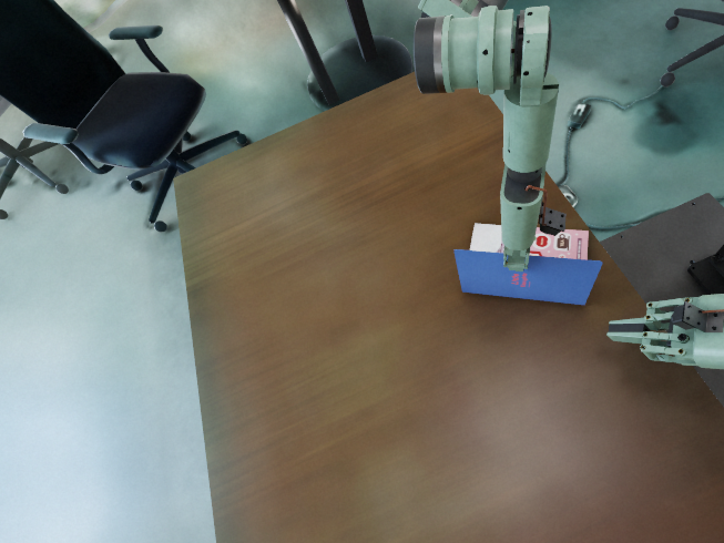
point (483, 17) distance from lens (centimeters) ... 31.0
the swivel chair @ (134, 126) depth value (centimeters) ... 190.4
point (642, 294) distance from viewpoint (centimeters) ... 100.5
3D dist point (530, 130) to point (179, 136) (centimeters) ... 187.8
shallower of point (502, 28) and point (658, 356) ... point (502, 28)
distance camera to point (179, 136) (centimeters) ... 194.0
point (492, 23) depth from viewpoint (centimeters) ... 30.6
